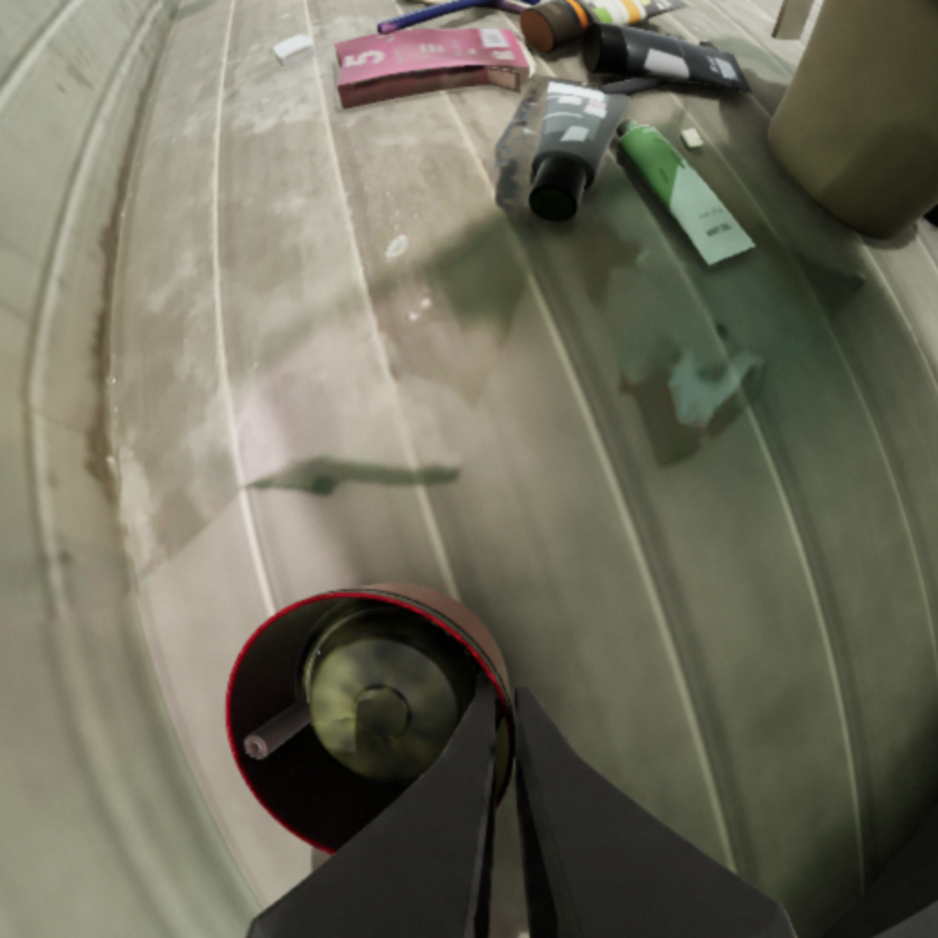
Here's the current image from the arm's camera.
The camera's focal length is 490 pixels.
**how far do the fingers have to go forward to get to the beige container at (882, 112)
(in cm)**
8.5

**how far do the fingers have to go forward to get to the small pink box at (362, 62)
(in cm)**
17.0

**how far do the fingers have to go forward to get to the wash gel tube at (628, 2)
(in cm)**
18.5

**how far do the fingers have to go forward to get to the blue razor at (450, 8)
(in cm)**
20.2

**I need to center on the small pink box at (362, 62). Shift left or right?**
left

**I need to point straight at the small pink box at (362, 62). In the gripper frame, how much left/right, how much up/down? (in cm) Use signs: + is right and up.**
(-7.3, 23.3)

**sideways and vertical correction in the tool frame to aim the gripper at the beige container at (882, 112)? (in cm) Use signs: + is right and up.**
(16.8, 19.1)

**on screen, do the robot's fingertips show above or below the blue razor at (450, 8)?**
below

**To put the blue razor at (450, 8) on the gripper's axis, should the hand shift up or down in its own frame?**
up

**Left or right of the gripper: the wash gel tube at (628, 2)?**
right

